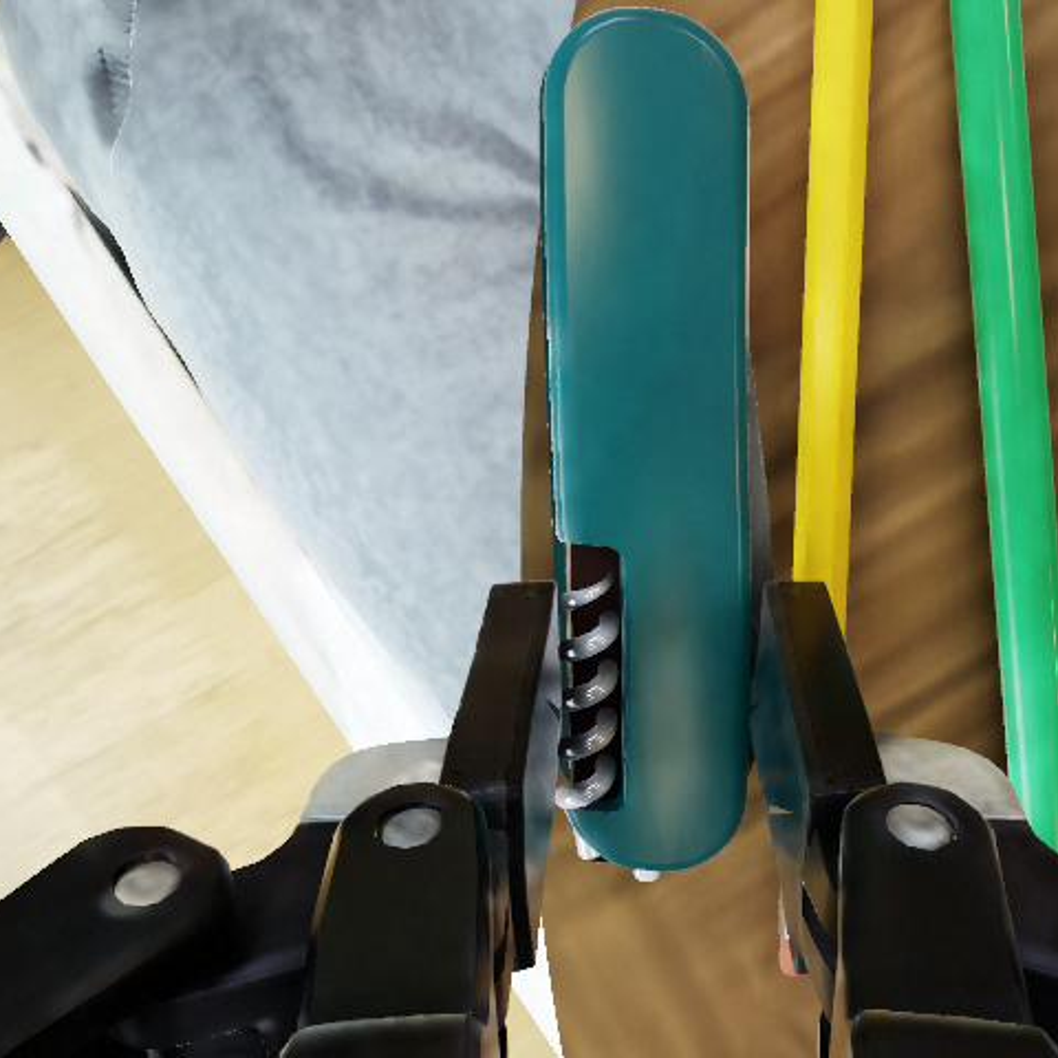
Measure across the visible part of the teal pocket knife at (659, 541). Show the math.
True span ≈ 9.1 cm
Edges: (645, 6), (669, 872)
Span in pixels = √((669 − 645)² + (872 − 6)²) = 866 px
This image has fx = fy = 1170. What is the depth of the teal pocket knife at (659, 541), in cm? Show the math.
Depth = focal length × true span / span in pixels = 1170 × 9.1 / 866 = 12.3 cm
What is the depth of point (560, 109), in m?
0.116
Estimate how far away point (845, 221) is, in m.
0.148
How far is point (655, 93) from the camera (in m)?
0.116
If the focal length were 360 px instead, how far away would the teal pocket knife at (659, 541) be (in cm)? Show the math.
Depth = focal length × true span / span in pixels = 360 × 9.1 / 866 = 3.8 cm
